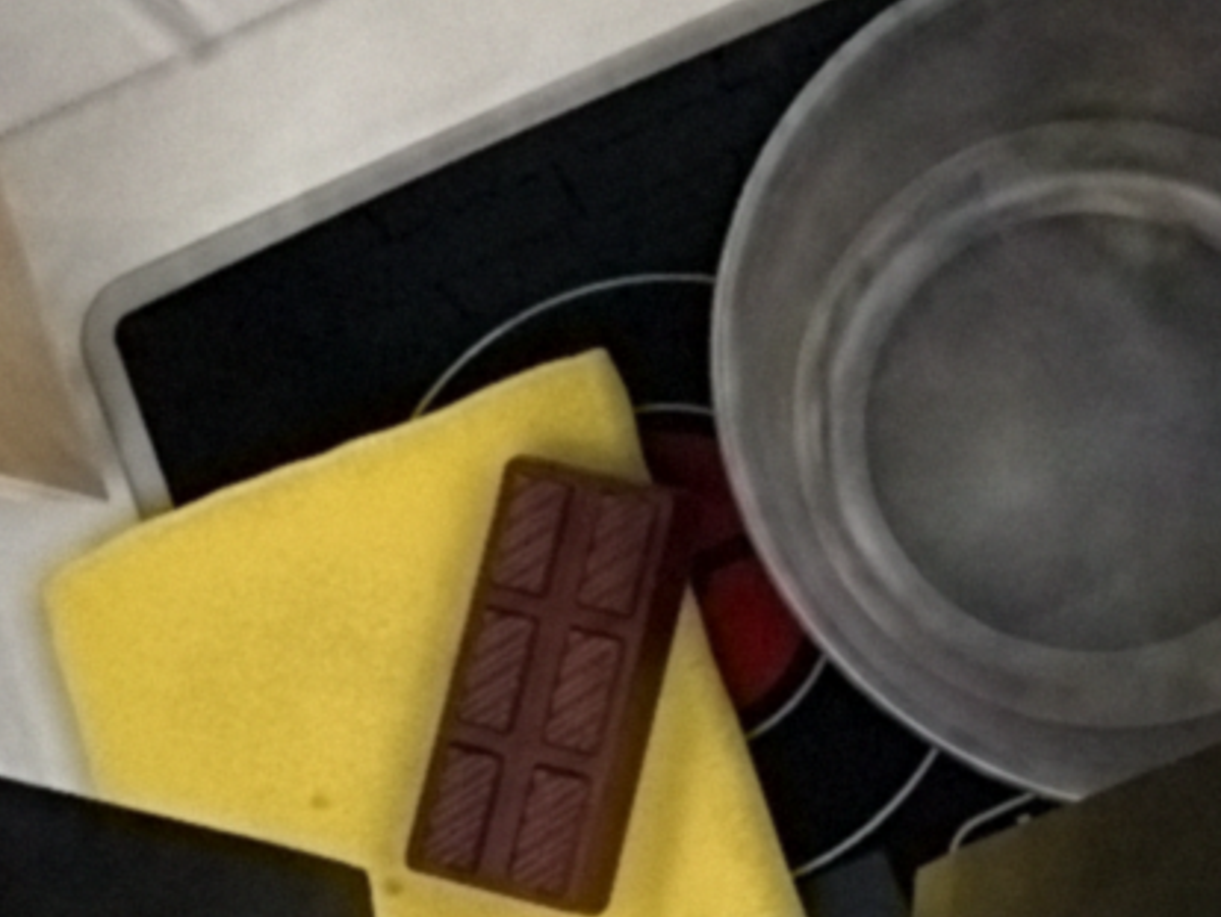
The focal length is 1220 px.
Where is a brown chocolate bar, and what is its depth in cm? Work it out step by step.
Position in the image: (579, 717)
Opposite edges: (502, 896), (608, 472)
Size in the image = √((608 − 502)² + (896 − 472)²) = 437 px
Physical size ≈ 6.7 cm
Distance = focal length × physical size ÷ size in the image = 1220 × 6.7 ÷ 437 = 18.7 cm
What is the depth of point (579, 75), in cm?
22.1
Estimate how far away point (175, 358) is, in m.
0.221
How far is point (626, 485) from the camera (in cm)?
19.3
